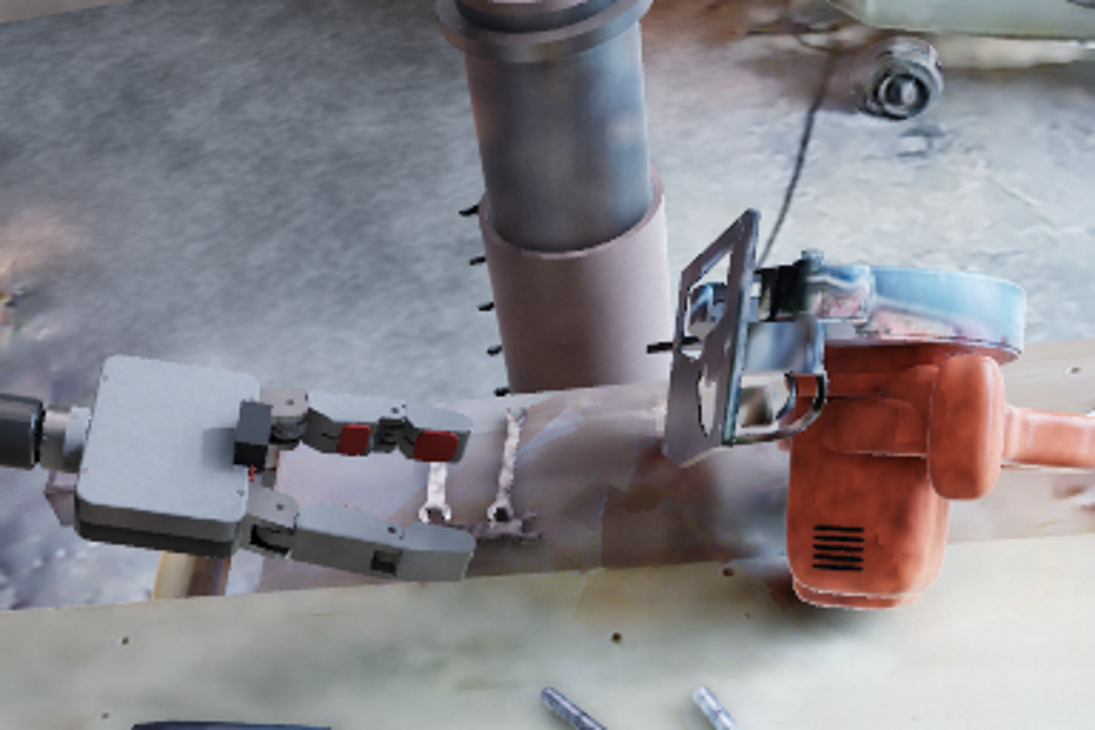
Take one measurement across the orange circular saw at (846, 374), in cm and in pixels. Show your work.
True span ~ 21.9 cm
Edges: (716, 236), (966, 501)
Apparent span = sqrt((966 - 716)**2 + (501 - 236)**2) = 364 px
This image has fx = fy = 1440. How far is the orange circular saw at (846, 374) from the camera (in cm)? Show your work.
Depth = focal length * true span / apparent span = 1440 * 21.9 / 364 = 86.6 cm
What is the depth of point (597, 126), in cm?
110.3
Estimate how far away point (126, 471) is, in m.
0.965
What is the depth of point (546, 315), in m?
1.232
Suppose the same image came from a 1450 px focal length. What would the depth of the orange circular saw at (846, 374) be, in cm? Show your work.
Depth = focal length * true span / apparent span = 1450 * 21.9 / 364 = 87.2 cm
